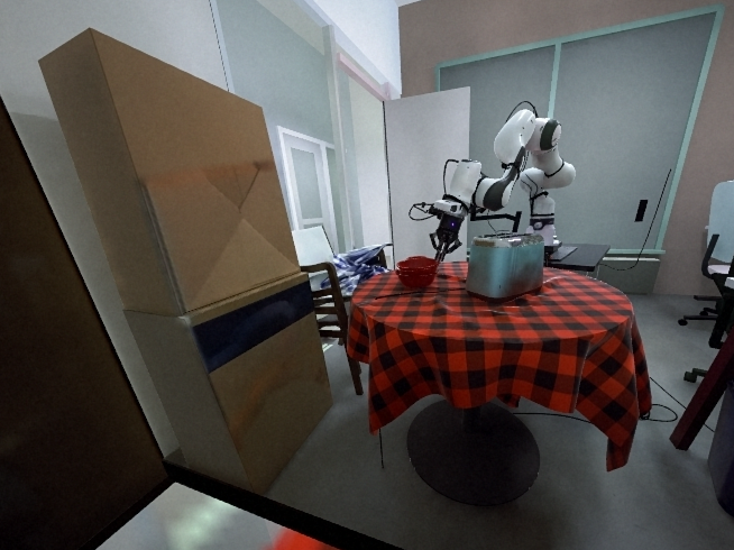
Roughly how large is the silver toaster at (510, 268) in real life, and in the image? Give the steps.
True span ≈ 23.4 cm
Edge pixels: (468, 268), (542, 268)
Span in the image = 542 - 468 = 74 px
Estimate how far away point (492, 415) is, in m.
1.333
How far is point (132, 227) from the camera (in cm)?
73.6
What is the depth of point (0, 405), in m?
0.738
